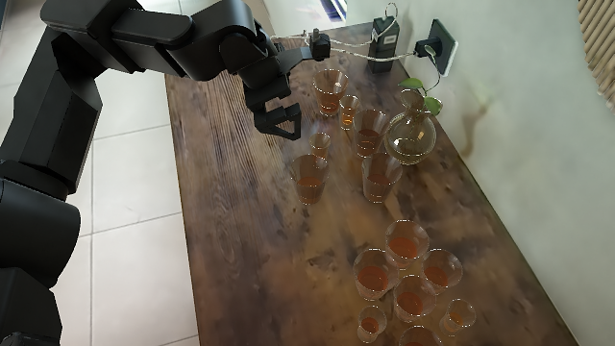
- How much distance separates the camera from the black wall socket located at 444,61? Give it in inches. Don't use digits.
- thirty-five inches
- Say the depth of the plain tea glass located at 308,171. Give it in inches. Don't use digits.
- thirty-four inches
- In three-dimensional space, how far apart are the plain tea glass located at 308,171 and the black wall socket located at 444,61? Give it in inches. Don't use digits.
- fifteen inches
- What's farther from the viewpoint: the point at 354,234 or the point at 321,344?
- the point at 354,234
